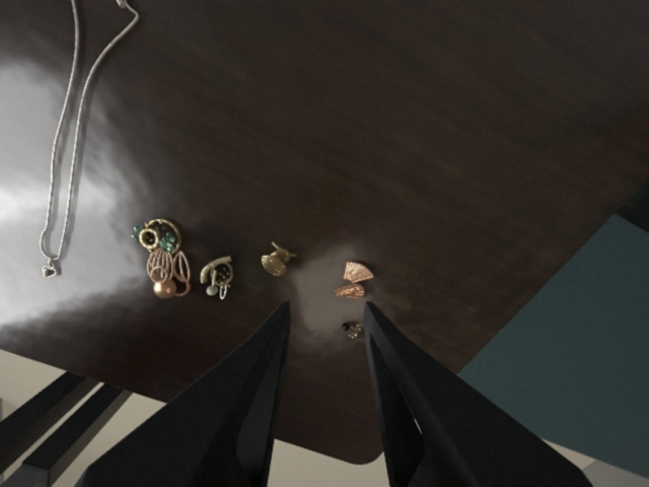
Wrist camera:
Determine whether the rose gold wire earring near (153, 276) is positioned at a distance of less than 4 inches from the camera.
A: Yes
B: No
B
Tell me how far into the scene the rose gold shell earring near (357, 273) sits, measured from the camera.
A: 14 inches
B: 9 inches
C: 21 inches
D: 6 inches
D
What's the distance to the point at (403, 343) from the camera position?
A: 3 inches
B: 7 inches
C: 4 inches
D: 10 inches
A
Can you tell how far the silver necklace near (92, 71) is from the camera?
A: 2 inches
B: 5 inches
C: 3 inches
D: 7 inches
B
